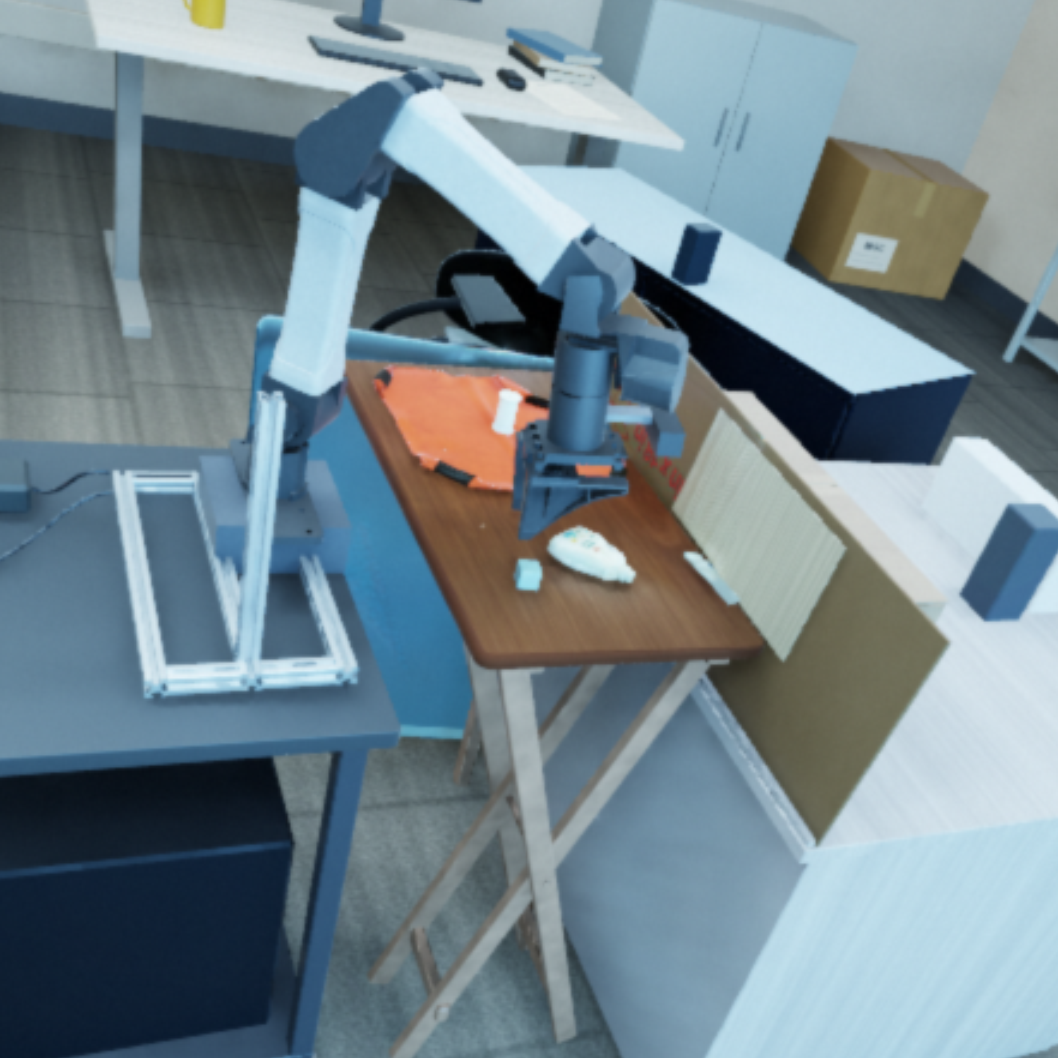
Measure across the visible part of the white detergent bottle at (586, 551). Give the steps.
Physical span ≈ 9.9 cm
Endpoints: (554, 535), (634, 575)
Apparent span = √((634 - 554)² + (575 - 535)²) = 89 px
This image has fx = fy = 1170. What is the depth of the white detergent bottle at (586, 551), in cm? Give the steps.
Distance = focal length × physical span / apparent span = 1170 × 9.9 / 89 = 130.1 cm
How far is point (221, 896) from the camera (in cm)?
127.2
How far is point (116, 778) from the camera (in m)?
1.27
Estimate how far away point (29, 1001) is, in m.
1.27
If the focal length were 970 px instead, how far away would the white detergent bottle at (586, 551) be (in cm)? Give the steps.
Distance = focal length × physical span / apparent span = 970 × 9.9 / 89 = 107.9 cm
